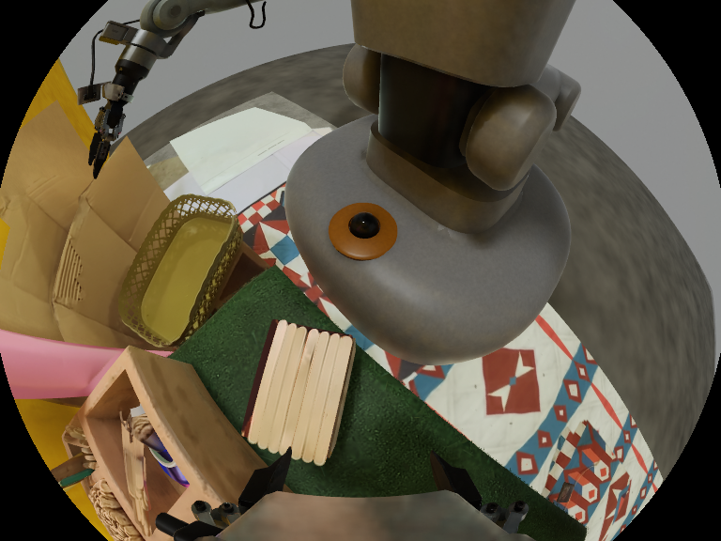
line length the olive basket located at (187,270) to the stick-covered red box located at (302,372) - 35.2 cm
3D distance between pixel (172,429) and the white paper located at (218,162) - 92.7 cm
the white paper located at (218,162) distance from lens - 78.8 cm
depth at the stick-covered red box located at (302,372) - 18.9 cm
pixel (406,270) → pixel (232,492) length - 30.1 cm
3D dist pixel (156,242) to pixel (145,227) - 5.8 cm
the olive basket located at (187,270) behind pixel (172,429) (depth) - 26.6 cm
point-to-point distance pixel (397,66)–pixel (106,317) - 57.2 cm
